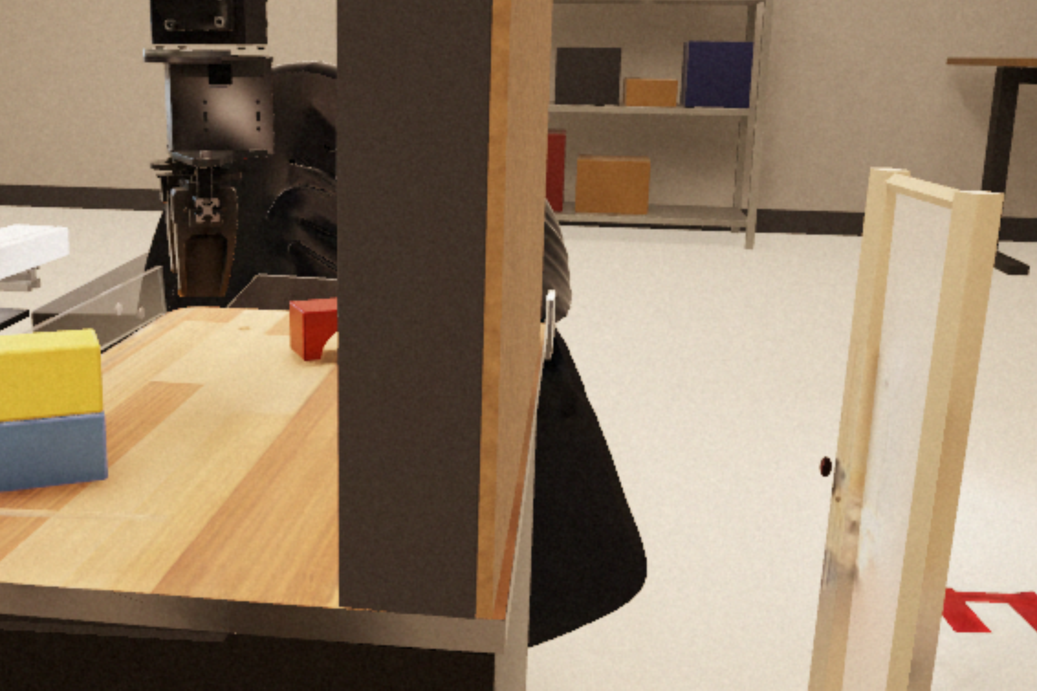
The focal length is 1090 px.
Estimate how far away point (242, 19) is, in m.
0.475
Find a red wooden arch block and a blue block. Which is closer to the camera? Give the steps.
Red wooden arch block: at (305, 319), depth ≈ 61.3 cm
Blue block: at (39, 462), depth ≈ 43.5 cm
Depths: 43.5 < 61.3
Answer: blue block
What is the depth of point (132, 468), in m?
0.461
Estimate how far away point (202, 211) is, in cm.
47.0
